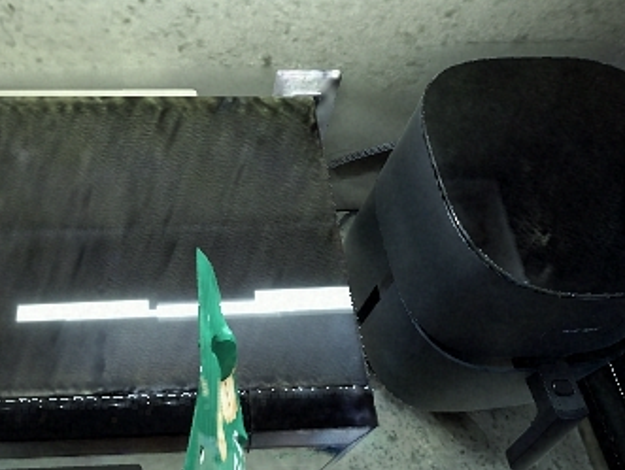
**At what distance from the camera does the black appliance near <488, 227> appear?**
48.9 centimetres

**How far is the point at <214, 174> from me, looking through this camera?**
48.3 centimetres

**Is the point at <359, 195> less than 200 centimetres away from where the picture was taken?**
Yes

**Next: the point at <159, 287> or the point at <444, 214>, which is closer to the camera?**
The point at <159, 287>

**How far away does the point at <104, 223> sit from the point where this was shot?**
43.5 centimetres

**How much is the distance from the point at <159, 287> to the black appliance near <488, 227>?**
27.5 centimetres

